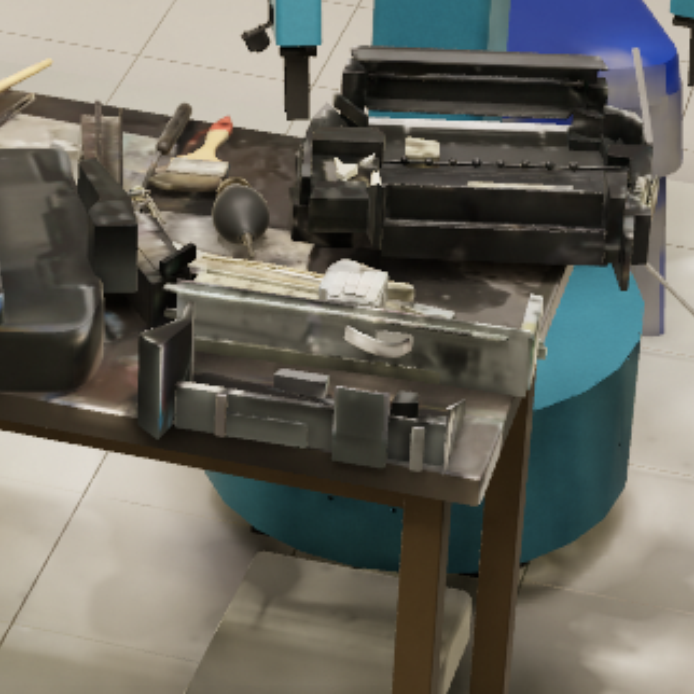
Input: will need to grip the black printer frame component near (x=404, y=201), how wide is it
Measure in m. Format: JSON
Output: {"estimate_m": 0.38}
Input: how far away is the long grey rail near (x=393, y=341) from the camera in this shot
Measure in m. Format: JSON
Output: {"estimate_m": 3.26}
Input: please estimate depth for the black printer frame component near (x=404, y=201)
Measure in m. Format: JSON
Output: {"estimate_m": 3.41}
